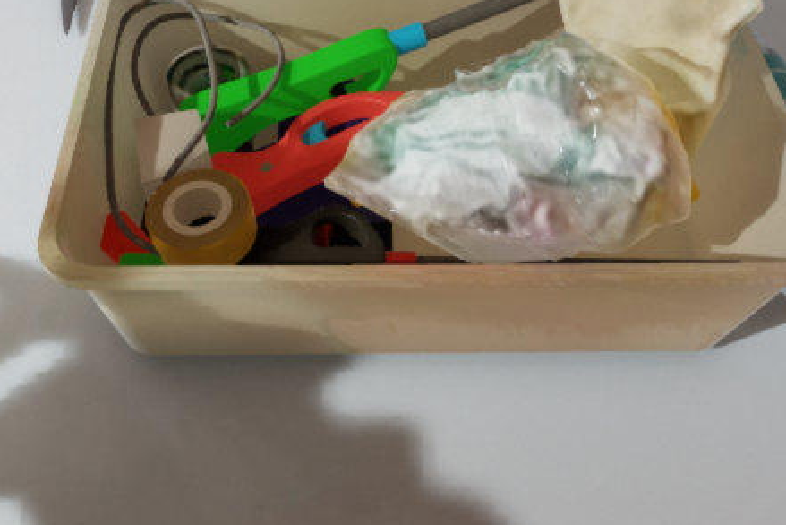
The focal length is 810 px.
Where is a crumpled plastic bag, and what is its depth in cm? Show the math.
Pixel: (589, 129)
Edge pixels: (385, 217), (671, 112)
Apparent size = √((671 - 385)² + (217 - 112)²) = 305 px
Actual size ≈ 10.9 cm
Depth = focal length · actual size / apparent size = 810 · 10.9 / 305 = 28.9 cm
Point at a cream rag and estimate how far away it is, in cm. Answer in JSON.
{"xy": [693, 15], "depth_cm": 33.6}
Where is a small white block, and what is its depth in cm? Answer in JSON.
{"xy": [170, 137], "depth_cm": 36.1}
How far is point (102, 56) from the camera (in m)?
0.367
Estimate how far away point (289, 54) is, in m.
0.440
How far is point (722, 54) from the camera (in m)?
0.334
